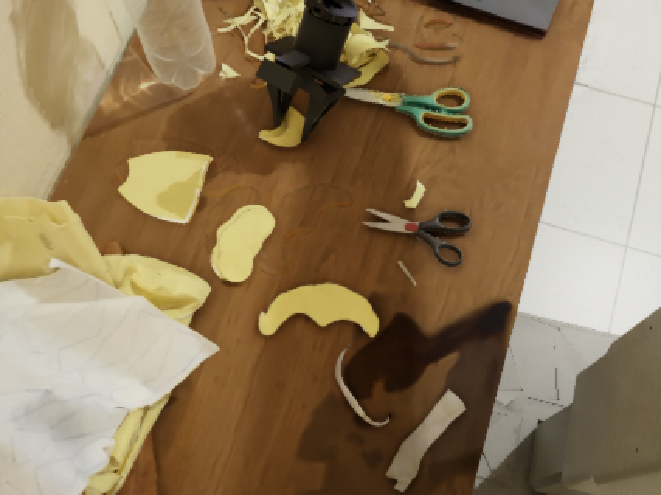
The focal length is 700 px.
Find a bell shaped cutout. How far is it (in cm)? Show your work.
Location: (148, 179)
Opposite edges: (128, 168), (199, 192)
Apparent size = sqrt((199 - 128)^2 + (192 - 168)^2) = 75 px
Physical size: about 9.6 cm
Distance from the camera = focal length * physical size / apparent size = 700 * 9.6 / 75 = 89.6 cm
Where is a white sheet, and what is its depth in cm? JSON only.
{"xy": [22, 368], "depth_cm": 67.5}
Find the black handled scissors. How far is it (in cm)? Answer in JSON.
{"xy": [397, 222], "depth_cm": 85.7}
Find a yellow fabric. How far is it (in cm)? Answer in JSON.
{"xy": [33, 219], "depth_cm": 76.8}
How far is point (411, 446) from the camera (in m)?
0.766
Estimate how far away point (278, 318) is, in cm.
81.7
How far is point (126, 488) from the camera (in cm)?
72.2
